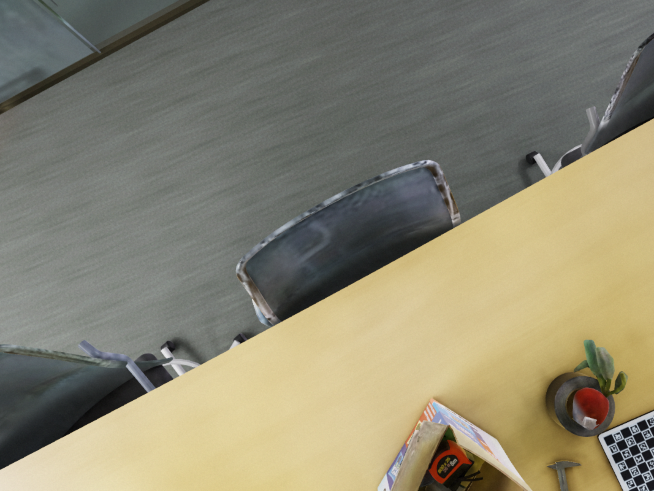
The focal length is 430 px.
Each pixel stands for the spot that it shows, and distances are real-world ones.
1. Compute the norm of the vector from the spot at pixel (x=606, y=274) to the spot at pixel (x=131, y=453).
I'd say 116.7cm.
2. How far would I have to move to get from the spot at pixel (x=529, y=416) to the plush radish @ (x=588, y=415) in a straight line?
approx 12.7cm
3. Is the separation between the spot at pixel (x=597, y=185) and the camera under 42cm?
nope
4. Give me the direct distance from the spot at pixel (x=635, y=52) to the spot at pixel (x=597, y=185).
My estimate is 28.4cm.
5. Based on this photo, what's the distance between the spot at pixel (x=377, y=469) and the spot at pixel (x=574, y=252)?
It's about 66.8cm.
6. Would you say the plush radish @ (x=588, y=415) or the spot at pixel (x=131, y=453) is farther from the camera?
The spot at pixel (x=131, y=453) is further.
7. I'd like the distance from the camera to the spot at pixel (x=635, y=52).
It's 87.6cm away.
